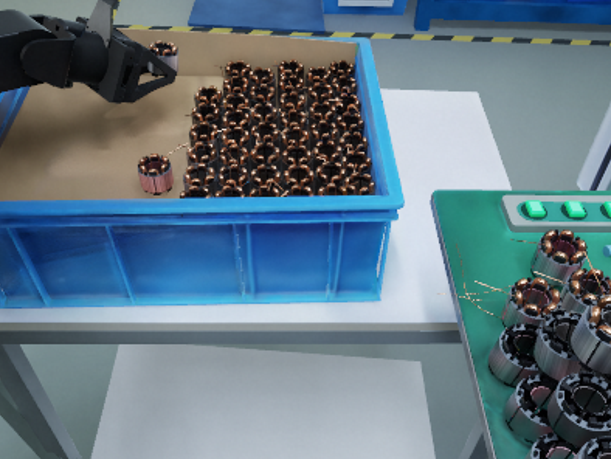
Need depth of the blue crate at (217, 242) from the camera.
69.1 cm
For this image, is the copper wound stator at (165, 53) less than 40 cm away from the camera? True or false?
false
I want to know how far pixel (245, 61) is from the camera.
89.1 cm
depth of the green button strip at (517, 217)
54.2 cm
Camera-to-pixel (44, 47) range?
63.9 cm
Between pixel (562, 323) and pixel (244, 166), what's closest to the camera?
pixel (562, 323)
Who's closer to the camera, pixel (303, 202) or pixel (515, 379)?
pixel (515, 379)
